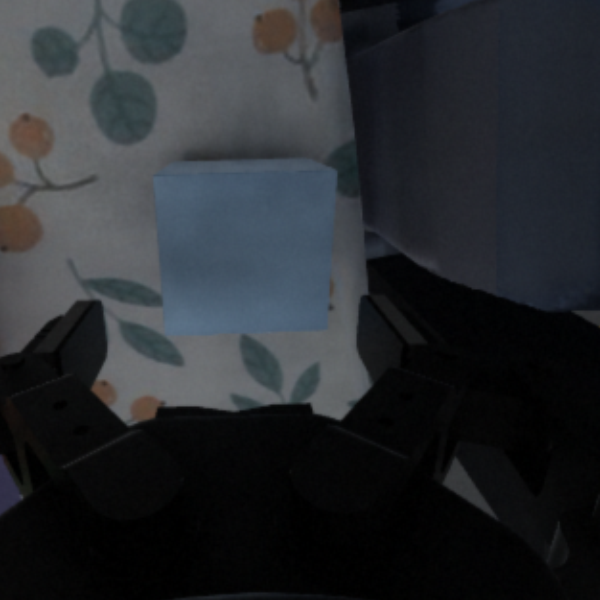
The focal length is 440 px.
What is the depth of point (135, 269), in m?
0.25
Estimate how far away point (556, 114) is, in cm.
29.6
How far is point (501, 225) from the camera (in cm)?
36.0
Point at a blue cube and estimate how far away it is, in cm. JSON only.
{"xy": [215, 276], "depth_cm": 18.1}
